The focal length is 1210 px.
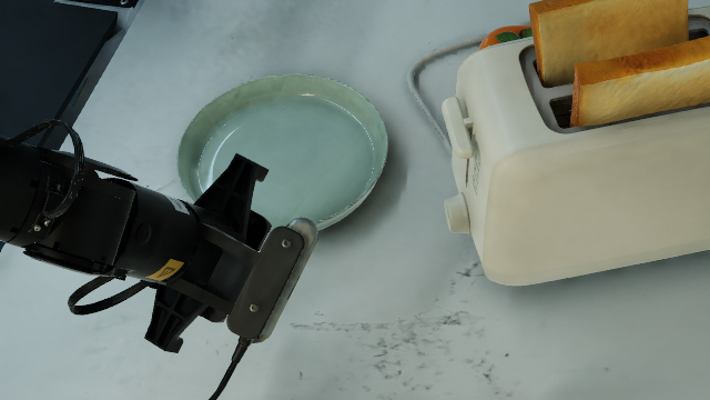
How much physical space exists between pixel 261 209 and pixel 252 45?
212 millimetres

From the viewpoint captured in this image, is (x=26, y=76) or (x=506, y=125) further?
(x=26, y=76)

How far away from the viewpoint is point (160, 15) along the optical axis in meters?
1.211

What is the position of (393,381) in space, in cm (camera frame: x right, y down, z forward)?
(2.9, 13.7, 91.5)

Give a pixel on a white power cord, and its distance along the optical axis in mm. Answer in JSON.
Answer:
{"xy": [430, 119], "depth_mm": 1078}

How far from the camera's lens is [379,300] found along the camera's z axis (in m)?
0.964

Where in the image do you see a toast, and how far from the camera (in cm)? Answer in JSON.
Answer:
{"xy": [669, 80], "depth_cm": 81.7}

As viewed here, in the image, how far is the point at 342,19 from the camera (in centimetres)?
118.3

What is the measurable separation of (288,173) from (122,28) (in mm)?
288

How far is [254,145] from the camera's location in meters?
1.079

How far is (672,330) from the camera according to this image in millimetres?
923

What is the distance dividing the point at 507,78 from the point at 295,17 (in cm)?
36.9

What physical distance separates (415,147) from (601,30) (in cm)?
24.7

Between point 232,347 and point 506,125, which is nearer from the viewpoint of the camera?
point 506,125

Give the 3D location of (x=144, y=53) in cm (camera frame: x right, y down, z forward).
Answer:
(-20.4, -14.1, 117.6)

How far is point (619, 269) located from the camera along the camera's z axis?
3.161ft

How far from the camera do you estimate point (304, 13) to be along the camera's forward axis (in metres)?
1.193

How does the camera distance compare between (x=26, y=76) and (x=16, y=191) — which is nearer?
(x=16, y=191)

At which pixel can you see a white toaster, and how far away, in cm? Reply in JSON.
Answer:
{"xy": [635, 177], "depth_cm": 85.6}

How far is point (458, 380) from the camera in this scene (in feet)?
2.988
